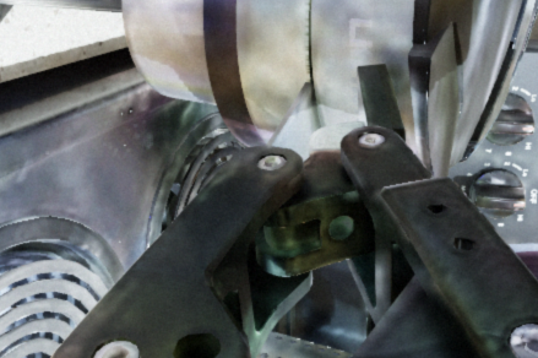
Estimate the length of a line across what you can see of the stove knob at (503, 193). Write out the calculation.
Actual span ~ 5.0 cm
Edges: (469, 193), (525, 193)
Span in pixels = 525 - 469 = 56 px
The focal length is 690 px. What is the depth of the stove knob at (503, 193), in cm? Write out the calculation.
Distance from the camera = focal length * actual span / span in pixels = 690 * 5.0 / 56 = 61.6 cm
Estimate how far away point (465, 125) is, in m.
0.21
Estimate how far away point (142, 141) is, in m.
0.50
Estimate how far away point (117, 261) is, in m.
0.49
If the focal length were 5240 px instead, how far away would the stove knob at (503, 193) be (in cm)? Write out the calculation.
Distance from the camera = focal length * actual span / span in pixels = 5240 * 5.0 / 56 = 467.9 cm
